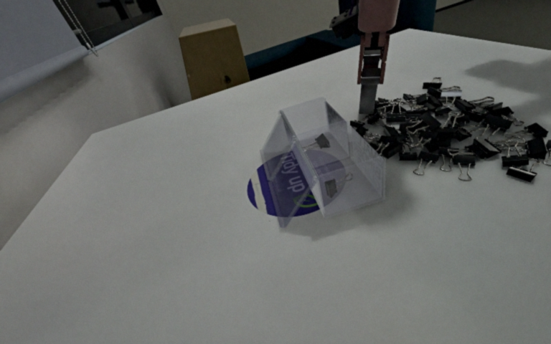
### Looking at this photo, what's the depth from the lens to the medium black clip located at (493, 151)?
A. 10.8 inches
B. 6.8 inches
A

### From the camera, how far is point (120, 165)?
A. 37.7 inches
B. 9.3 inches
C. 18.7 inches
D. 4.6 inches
C

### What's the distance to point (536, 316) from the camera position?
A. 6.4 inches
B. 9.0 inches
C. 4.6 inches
A

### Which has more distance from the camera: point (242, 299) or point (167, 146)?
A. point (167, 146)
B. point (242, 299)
A

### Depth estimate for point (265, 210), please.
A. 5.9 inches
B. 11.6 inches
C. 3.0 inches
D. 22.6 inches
B

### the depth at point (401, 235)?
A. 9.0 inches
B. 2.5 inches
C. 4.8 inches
A

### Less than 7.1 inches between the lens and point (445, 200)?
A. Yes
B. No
B

